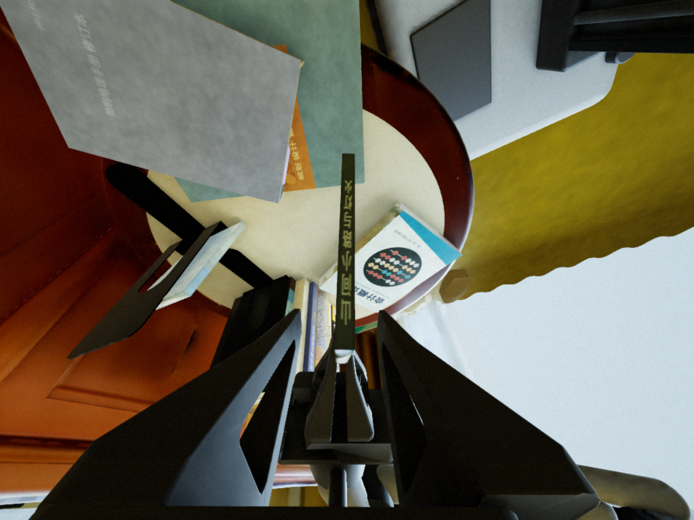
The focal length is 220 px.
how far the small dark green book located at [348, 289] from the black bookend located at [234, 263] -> 382 mm.
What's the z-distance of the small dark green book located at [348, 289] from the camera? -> 105 mm.
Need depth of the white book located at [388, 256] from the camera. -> 399 mm.
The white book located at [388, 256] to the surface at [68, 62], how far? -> 393 mm.
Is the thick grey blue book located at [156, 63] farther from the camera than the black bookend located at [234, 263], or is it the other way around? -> The black bookend.
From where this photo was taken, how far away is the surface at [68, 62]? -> 162 mm.
